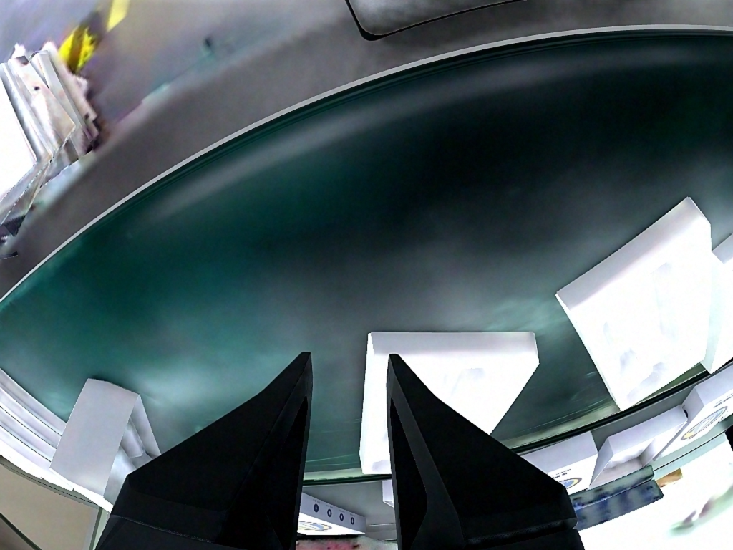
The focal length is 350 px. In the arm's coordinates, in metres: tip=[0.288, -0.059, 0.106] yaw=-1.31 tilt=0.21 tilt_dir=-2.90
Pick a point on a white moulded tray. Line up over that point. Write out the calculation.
White moulded tray: at (655, 279)
Going straight down, the gripper lands at: (353, 263)
Error right in the picture ≈ 0.180 m
Error up in the picture ≈ 0.001 m
Picture right, in the arm's axes = (cos(yaw), sin(yaw)) = (cos(-1.31), sin(-1.31)) = (0.258, -0.966)
Picture up, in the arm's axes = (-sin(yaw), cos(yaw)) = (0.966, 0.258)
Move = error right · picture right + error up · picture up = 0.180 · (0.258, -0.966) + 0.001 · (0.966, 0.258) = (0.047, -0.174) m
New position = tip + move = (0.288, -0.059) + (0.047, -0.174) = (0.335, -0.233) m
Distance to move = √(0.047² + (-0.174)²) = 0.180 m
Lined up to begin with (within 0.02 m)? 0.180 ≥ 0.02, so no
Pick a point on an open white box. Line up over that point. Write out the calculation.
Open white box: at (634, 443)
Going straight down, the gripper lands at: (353, 263)
Error right in the picture ≈ 0.308 m
Error up in the picture ≈ -0.206 m
Picture right, in the arm's axes = (cos(yaw), sin(yaw)) = (cos(-1.31), sin(-1.31)) = (0.258, -0.966)
Picture up, in the arm's axes = (-sin(yaw), cos(yaw)) = (0.966, 0.258)
Move = error right · picture right + error up · picture up = 0.308 · (0.258, -0.966) + (-0.206) · (0.966, 0.258) = (-0.120, -0.351) m
New position = tip + move = (0.288, -0.059) + (-0.120, -0.351) = (0.168, -0.410) m
Distance to move = √((-0.120)² + (-0.351)²) = 0.371 m
Lined up to begin with (within 0.02 m)? 0.371 ≥ 0.02, so no
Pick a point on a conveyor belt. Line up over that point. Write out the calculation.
Conveyor belt: at (622, 423)
Going straight down, the gripper lands at: (353, 263)
Error right in the picture ≈ 0.283 m
Error up in the picture ≈ -0.187 m
Picture right, in the arm's axes = (cos(yaw), sin(yaw)) = (cos(-1.31), sin(-1.31)) = (0.258, -0.966)
Picture up, in the arm's axes = (-sin(yaw), cos(yaw)) = (0.966, 0.258)
Move = error right · picture right + error up · picture up = 0.283 · (0.258, -0.966) + (-0.187) · (0.966, 0.258) = (-0.108, -0.322) m
New position = tip + move = (0.288, -0.059) + (-0.108, -0.322) = (0.180, -0.381) m
Distance to move = √((-0.108)² + (-0.322)²) = 0.340 m
Lined up to begin with (within 0.02 m)? 0.340 ≥ 0.02, so no
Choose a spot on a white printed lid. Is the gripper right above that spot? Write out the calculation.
White printed lid: at (710, 404)
Going straight down, the gripper lands at: (353, 263)
Error right in the picture ≈ 0.382 m
Error up in the picture ≈ -0.138 m
Picture right, in the arm's axes = (cos(yaw), sin(yaw)) = (cos(-1.31), sin(-1.31)) = (0.258, -0.966)
Picture up, in the arm's axes = (-sin(yaw), cos(yaw)) = (0.966, 0.258)
Move = error right · picture right + error up · picture up = 0.382 · (0.258, -0.966) + (-0.138) · (0.966, 0.258) = (-0.035, -0.405) m
New position = tip + move = (0.288, -0.059) + (-0.035, -0.405) = (0.253, -0.464) m
Distance to move = √((-0.035)² + (-0.405)²) = 0.407 m
Lined up (within 0.02 m)? 0.407 ≥ 0.02, so no
